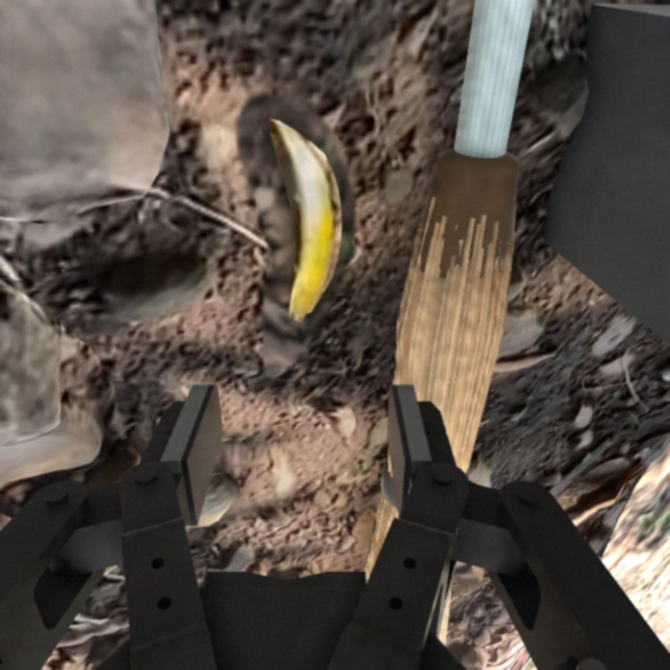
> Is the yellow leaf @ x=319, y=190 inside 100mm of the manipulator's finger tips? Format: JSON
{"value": false}
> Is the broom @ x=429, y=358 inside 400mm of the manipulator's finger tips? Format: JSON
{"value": true}
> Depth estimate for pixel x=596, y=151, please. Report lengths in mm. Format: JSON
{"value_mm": 329}
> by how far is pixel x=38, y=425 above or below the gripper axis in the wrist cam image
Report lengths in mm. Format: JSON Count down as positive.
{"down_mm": 42}
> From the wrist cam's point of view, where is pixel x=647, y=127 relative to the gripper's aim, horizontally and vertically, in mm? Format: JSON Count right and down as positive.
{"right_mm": 169, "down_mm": -60}
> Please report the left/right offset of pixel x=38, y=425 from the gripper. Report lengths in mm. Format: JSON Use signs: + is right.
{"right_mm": -115}
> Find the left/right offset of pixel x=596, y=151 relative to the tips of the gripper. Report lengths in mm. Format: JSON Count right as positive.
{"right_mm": 161}
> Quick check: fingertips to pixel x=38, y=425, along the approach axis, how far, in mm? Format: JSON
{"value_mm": 50}
